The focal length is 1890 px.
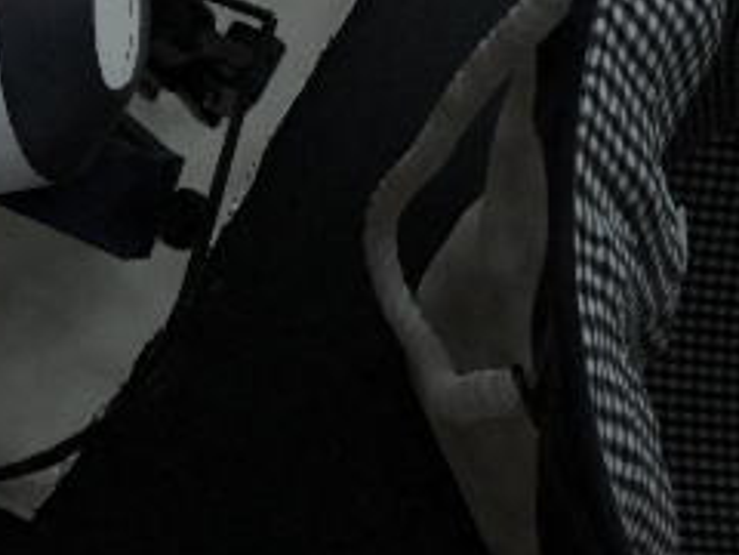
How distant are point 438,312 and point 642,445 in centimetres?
33.4

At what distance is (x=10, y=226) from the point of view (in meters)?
0.887

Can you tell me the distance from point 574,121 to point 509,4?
1.581 feet

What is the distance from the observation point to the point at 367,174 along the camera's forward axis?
0.911 metres

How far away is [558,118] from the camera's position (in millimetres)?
455

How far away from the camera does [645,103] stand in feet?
1.633

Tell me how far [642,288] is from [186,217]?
18.5cm

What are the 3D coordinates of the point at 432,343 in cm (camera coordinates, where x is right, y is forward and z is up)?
(2.3, 69.5, -2.4)

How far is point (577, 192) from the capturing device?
46.6 cm

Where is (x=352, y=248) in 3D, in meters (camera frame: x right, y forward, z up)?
(-0.008, 0.906, 0.014)

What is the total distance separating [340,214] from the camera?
2.978ft

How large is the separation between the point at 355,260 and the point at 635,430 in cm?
42.4

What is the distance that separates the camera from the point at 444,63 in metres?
0.921

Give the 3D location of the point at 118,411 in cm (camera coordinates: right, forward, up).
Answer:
(-8.4, 63.8, -4.5)

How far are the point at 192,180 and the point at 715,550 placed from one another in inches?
11.76

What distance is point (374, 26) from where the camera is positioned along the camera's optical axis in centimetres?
92.1

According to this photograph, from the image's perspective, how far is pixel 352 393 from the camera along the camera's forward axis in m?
0.898

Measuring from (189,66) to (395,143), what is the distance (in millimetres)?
166
